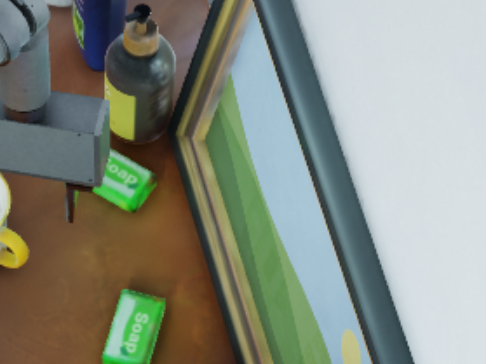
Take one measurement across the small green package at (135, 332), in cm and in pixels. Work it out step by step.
Actual size ≈ 4.7 cm
Edge pixels: (111, 326), (156, 339)
Apparent size = √((156 - 111)² + (339 - 326)²) = 47 px
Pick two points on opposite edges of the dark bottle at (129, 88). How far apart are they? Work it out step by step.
Actual size ≈ 7.1 cm
Edge pixels: (104, 88), (174, 88)
Apparent size = 174 - 104 = 70 px
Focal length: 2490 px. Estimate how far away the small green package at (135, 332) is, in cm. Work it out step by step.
Depth = focal length · actual size / apparent size = 2490 · 4.7 / 47 = 249.0 cm
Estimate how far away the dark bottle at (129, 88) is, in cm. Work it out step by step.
Depth = focal length · actual size / apparent size = 2490 · 7.1 / 70 = 252.6 cm
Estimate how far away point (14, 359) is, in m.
2.510
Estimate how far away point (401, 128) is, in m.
2.006
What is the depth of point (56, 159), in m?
2.344
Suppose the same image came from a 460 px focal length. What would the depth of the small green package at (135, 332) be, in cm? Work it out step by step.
Depth = focal length · actual size / apparent size = 460 · 4.7 / 47 = 46.0 cm
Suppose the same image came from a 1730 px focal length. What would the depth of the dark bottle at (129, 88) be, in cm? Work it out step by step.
Depth = focal length · actual size / apparent size = 1730 · 7.1 / 70 = 175.5 cm
